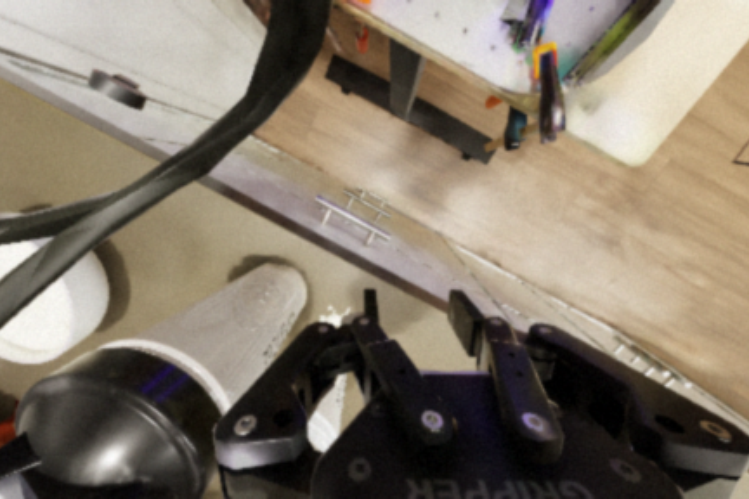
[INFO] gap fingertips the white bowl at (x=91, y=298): 33.9 centimetres
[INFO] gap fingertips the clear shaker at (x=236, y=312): 12.3 centimetres
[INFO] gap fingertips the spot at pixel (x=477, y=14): 37.2 centimetres
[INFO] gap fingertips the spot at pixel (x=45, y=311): 39.9 centimetres
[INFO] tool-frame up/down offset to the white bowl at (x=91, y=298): down 4.8 centimetres
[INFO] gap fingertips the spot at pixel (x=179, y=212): 28.1 centimetres
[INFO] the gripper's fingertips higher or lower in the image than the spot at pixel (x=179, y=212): lower
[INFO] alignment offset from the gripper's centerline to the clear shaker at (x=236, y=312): left 12.1 centimetres, down 1.7 centimetres
